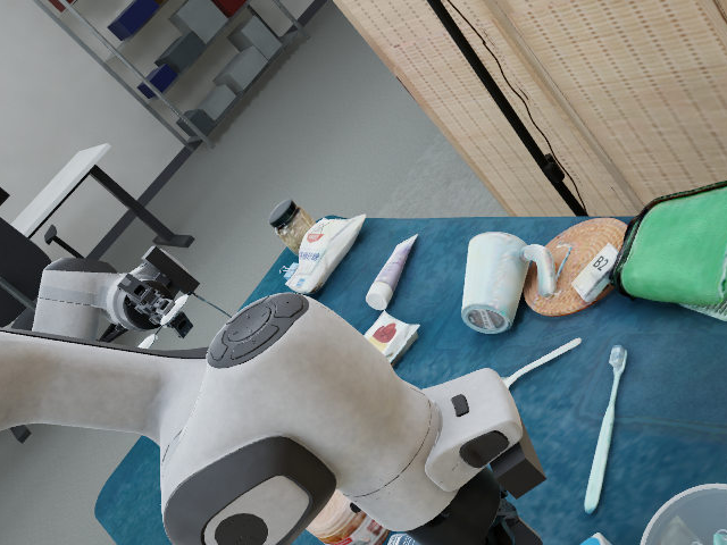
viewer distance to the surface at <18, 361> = 0.56 meters
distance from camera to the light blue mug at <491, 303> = 1.00 meters
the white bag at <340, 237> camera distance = 1.50 meters
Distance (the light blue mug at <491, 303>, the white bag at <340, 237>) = 0.54 meters
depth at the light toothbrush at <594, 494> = 0.76 meters
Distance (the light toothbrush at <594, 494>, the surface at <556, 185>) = 1.10 meters
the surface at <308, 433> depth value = 0.52 meters
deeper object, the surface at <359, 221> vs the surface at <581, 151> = the surface at <581, 151>
